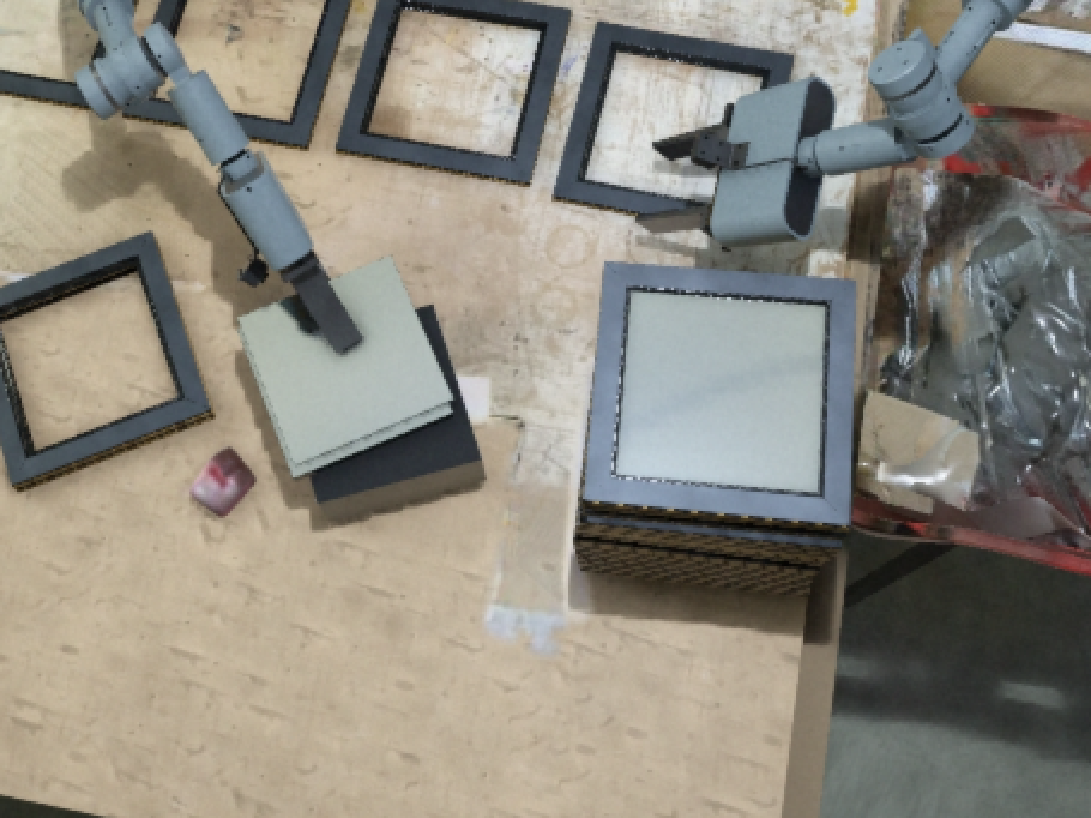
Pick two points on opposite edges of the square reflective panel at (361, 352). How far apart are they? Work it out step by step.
True size ≈ 15.9 cm
Endpoints: (266, 392), (421, 328)
Apparent size = √((421 - 266)² + (392 - 328)²) = 168 px
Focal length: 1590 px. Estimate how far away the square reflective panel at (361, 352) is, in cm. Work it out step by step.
Depth = focal length × true size / apparent size = 1590 × 15.9 / 168 = 150.5 cm
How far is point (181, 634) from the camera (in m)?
1.510
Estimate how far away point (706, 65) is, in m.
1.658
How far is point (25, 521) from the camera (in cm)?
156.7
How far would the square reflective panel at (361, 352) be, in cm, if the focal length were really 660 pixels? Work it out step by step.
Depth = focal length × true size / apparent size = 660 × 15.9 / 168 = 62.5 cm
